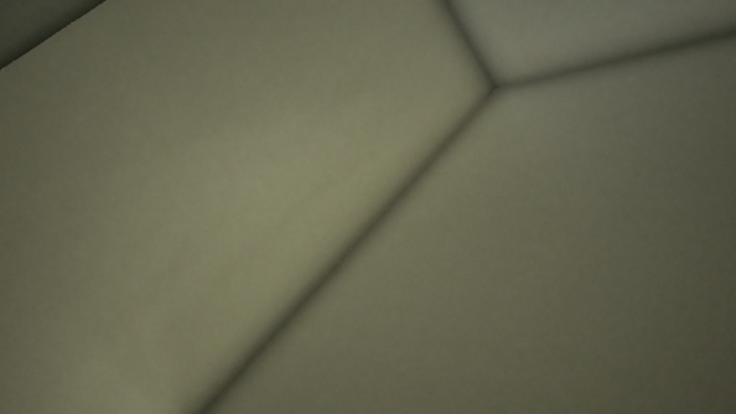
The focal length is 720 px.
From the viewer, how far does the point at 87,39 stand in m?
0.339

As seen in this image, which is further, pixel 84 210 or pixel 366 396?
pixel 84 210

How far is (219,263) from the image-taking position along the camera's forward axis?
37.5 centimetres

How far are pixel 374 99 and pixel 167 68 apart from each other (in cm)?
13.1

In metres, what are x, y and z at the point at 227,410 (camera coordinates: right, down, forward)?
(-0.069, 0.100, 0.352)

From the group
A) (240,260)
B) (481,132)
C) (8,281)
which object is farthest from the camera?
(481,132)

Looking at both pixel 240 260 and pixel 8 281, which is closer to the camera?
pixel 8 281

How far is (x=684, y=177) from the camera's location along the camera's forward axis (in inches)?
11.64

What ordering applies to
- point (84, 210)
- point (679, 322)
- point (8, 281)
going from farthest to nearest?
point (84, 210), point (8, 281), point (679, 322)

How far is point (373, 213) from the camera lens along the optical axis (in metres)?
0.437

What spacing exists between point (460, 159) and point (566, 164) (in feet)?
0.300

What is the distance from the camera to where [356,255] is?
0.413 metres

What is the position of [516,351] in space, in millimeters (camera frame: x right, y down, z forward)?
(55, 53, 267)

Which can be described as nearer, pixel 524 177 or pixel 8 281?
pixel 8 281

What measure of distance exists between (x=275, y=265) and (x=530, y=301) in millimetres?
158

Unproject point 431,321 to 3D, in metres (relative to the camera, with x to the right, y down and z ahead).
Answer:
(0.028, 0.050, 0.314)

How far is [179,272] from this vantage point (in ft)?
1.184

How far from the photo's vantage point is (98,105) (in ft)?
1.118

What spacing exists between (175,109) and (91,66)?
45 millimetres

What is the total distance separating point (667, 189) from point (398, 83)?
20.0 cm

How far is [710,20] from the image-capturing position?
1.239 ft

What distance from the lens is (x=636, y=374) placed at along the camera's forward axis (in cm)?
22.6
